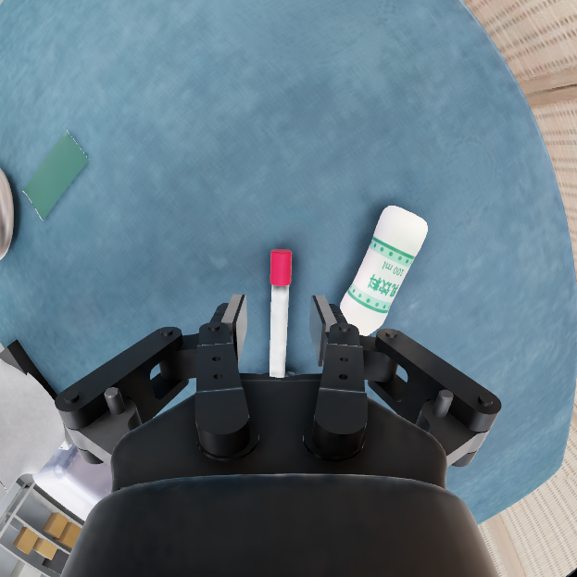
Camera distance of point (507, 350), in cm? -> 27 centimeters
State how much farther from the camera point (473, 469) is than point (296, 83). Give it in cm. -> 18 centimeters
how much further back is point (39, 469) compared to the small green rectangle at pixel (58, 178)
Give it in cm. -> 4 centimeters
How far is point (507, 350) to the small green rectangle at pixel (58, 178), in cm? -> 51 centimeters
